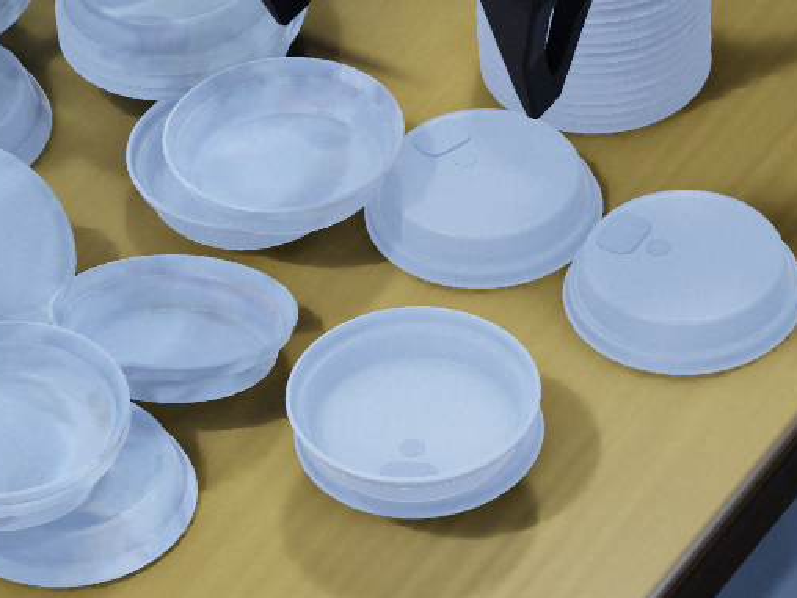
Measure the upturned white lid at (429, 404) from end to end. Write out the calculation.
Real span: about 8.4 cm
Edge pixels: (285, 404), (539, 404)
Span in the image = 539 - 285 = 254 px
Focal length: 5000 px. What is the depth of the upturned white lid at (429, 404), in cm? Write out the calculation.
Depth = focal length * real span / span in the image = 5000 * 8.4 / 254 = 165.4 cm
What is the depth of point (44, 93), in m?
1.82
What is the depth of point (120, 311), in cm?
173.3
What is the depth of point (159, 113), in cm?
179.2
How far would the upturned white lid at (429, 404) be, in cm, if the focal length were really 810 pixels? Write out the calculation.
Depth = focal length * real span / span in the image = 810 * 8.4 / 254 = 26.8 cm
